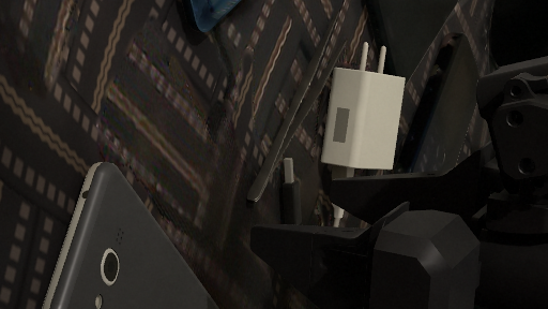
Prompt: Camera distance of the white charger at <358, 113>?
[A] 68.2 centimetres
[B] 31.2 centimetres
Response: A

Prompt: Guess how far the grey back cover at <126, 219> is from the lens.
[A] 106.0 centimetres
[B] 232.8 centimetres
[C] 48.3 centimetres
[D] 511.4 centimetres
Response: C

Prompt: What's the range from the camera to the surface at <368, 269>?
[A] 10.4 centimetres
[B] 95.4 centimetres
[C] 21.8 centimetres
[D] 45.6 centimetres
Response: D

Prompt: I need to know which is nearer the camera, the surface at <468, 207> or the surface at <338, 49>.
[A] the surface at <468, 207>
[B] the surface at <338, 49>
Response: A

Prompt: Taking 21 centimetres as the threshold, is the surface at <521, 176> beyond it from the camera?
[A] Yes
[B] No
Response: A

